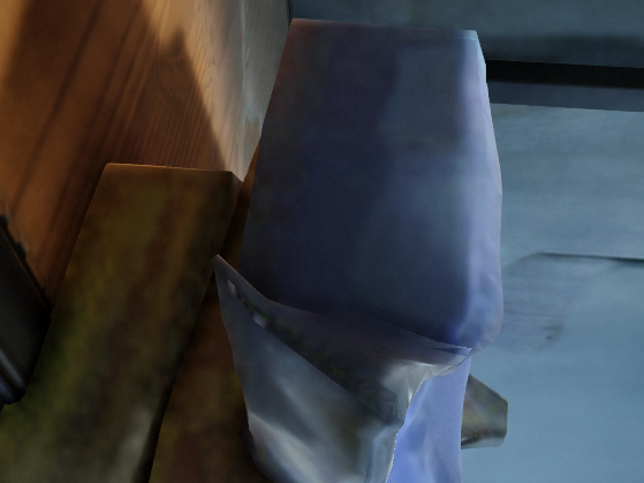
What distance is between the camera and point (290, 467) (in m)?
0.122

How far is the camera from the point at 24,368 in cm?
14.5

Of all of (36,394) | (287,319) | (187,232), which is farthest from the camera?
(187,232)

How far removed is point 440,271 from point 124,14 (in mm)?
115

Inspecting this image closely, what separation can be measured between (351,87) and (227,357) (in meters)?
0.058

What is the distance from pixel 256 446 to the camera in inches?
5.18

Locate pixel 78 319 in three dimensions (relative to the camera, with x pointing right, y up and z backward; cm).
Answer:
(-4.8, -1.5, -15.5)

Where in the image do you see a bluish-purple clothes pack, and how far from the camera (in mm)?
(350, 355), 94 mm

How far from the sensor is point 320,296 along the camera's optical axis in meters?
0.111

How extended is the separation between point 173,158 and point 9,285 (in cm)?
10.6

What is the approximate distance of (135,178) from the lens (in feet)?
0.578

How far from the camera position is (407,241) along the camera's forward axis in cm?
11.4

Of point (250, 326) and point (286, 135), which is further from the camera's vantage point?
point (286, 135)

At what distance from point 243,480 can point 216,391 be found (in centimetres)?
1.8

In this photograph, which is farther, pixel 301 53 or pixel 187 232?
pixel 187 232

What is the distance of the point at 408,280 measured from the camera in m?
0.112

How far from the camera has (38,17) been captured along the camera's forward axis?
5.64 inches

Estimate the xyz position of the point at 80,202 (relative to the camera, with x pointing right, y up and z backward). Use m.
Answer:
(-0.051, 0.008, -0.168)
